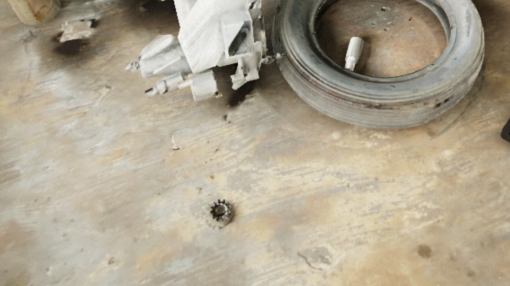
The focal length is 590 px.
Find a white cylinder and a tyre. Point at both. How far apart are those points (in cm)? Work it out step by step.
White cylinder: at (350, 61), depth ≈ 111.3 cm
Tyre: at (398, 104), depth ≈ 98.0 cm
Offset across the image ≈ 9.7 cm
Depth offset = 111.3 - 98.0 = 13.3 cm
Total distance = sqrt(offset across the image^2 + depth offset^2) = sqrt(9.7^2 + 13.3^2) = 16.5 cm
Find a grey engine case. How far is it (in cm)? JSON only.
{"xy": [217, 22], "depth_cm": 96.8}
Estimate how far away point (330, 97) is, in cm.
100.7
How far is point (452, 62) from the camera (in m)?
1.023
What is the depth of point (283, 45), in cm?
107.2
